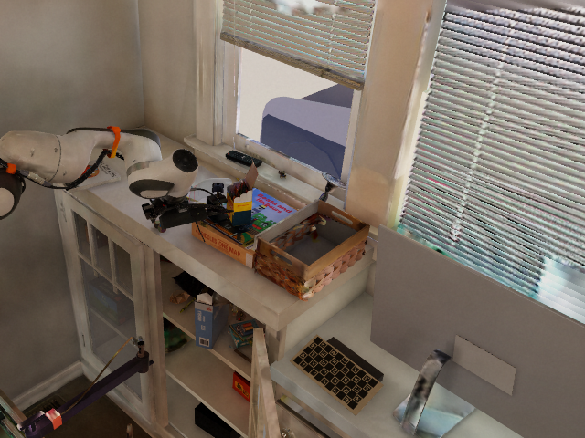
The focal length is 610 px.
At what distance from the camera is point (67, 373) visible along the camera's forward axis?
2724mm

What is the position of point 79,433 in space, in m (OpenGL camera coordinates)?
(-0.875, -0.886, -2.496)

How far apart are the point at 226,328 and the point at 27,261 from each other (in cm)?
85.4

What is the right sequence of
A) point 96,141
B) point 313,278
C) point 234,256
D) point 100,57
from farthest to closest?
point 100,57, point 234,256, point 313,278, point 96,141

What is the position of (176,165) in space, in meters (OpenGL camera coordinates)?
(-0.291, 0.135, -1.527)

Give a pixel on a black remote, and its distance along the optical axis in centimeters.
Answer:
[246,161], 210.8 centimeters

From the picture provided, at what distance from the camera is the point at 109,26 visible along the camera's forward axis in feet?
7.187

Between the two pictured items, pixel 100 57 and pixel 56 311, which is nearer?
pixel 100 57

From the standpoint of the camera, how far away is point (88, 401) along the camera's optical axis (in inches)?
41.54

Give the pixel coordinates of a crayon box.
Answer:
[241,203]

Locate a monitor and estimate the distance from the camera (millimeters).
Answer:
(494, 332), 1443 millimeters

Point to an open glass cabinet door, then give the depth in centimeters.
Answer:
(264, 405), 147.7 centimeters

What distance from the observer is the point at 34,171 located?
1322mm

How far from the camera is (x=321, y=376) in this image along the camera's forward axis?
1.683m

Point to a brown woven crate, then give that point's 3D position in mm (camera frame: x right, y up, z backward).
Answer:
(320, 247), at (85, -88, -1855)

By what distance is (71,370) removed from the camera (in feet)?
8.987

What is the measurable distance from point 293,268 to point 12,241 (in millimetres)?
1219

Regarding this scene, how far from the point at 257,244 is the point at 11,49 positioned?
1054mm

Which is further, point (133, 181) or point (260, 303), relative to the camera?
point (260, 303)

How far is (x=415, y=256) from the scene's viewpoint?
1.517 m

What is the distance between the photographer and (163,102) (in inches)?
93.23

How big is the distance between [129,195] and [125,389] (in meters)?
0.922
